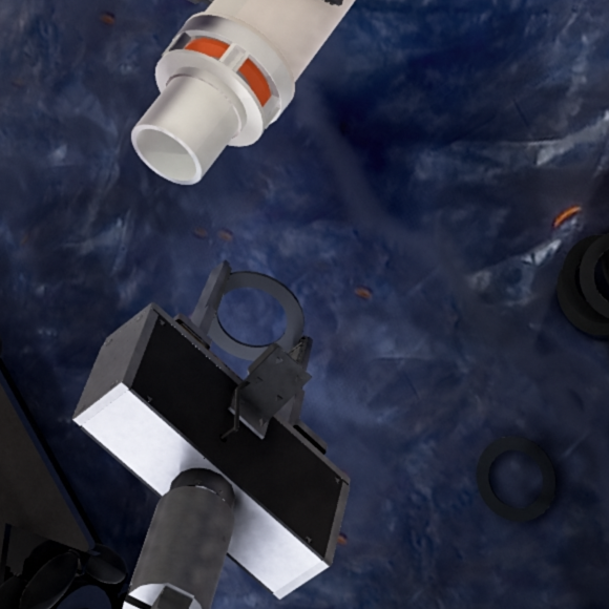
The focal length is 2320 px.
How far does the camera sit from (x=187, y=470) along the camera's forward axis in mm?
1259

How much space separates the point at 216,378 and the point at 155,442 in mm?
65

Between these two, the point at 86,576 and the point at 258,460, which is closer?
the point at 258,460

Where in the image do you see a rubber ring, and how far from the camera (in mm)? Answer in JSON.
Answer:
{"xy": [290, 333], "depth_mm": 1418}

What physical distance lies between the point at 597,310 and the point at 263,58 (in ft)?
1.207

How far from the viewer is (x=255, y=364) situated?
131.3 centimetres

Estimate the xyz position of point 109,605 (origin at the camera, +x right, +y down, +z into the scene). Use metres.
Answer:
(-0.157, 0.242, 1.861)

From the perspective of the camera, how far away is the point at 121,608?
1.880 metres

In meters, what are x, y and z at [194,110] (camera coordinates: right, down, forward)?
(-0.067, -0.118, 1.414)

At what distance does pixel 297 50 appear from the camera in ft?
4.776

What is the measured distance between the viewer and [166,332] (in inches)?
50.73

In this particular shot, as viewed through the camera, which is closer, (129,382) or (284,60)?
(129,382)

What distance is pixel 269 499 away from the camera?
50.12 inches

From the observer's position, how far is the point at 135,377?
48.98 inches

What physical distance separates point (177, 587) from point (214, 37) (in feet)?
1.319

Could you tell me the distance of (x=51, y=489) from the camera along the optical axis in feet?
5.769

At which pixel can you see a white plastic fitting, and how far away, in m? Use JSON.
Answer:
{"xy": [182, 155], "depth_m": 1.453}

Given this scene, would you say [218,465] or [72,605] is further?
[72,605]

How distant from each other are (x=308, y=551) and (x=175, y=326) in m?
0.146
